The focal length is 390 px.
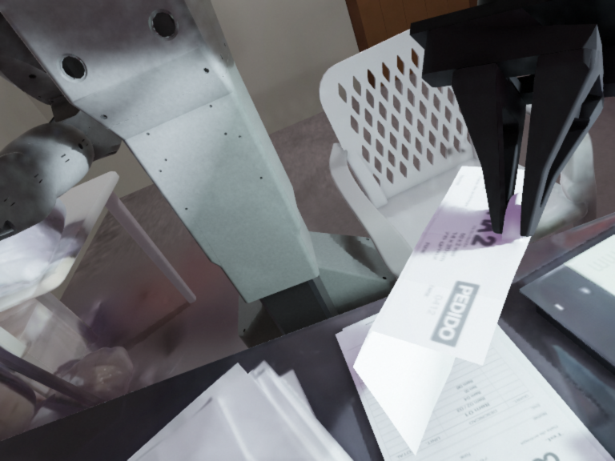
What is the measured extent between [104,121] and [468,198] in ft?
1.579

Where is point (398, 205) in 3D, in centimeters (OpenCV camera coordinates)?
(28.9, -8.0, 122.7)

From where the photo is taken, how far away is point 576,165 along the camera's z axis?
963mm

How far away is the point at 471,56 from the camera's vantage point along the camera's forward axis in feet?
0.579

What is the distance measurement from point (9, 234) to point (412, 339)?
51.1cm

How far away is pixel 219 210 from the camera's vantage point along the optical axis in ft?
2.134

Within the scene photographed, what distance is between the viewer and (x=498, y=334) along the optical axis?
352 mm

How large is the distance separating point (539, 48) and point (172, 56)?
0.412 m

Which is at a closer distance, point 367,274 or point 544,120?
point 544,120

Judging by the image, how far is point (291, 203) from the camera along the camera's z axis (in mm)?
683

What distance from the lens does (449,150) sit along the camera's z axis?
1.252 metres

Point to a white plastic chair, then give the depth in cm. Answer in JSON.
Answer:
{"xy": [383, 218], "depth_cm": 96.5}

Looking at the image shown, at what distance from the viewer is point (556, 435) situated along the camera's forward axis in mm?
278

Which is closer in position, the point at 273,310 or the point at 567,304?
the point at 567,304

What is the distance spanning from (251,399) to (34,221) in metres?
0.365

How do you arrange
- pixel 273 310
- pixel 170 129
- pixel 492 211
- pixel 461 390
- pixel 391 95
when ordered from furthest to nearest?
pixel 391 95 > pixel 273 310 > pixel 170 129 > pixel 461 390 > pixel 492 211

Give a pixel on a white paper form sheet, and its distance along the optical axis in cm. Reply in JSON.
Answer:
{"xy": [436, 317], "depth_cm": 17.2}

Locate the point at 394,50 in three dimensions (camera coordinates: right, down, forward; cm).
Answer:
(25.5, -52.8, 113.2)

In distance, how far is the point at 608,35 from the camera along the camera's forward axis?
6.99 inches
